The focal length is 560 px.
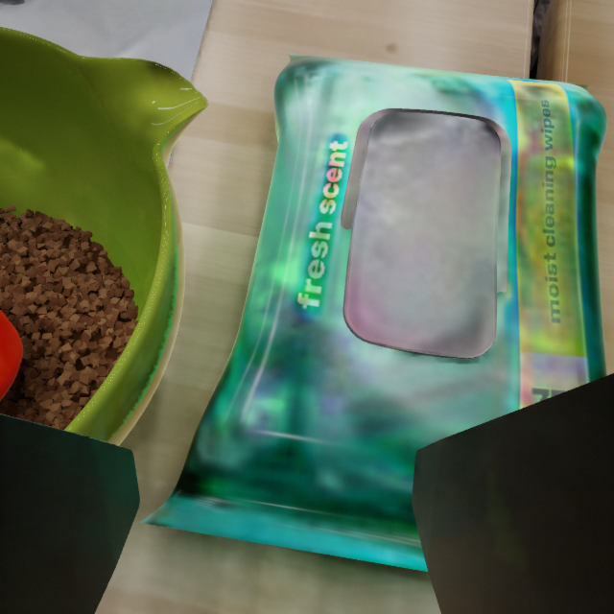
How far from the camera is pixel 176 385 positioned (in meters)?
0.24

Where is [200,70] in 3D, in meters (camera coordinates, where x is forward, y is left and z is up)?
(0.314, 0.059, 0.133)

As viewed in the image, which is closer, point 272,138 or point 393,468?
point 393,468

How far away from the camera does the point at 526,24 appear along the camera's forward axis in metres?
0.33

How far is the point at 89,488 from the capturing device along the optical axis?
76 millimetres

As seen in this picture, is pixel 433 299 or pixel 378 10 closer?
pixel 433 299

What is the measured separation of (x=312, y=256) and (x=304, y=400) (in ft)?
0.18

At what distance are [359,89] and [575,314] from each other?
13.4 centimetres

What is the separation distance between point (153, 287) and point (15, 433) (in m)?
0.10

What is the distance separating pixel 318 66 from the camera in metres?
0.26

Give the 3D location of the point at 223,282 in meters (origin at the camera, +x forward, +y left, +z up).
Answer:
(0.257, 0.039, 0.011)

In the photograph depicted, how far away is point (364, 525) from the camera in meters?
0.19

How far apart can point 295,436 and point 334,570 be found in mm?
59

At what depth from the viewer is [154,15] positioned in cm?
32.9

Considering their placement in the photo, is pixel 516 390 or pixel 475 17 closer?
pixel 516 390

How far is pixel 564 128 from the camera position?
0.24m

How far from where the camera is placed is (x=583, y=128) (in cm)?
24.2
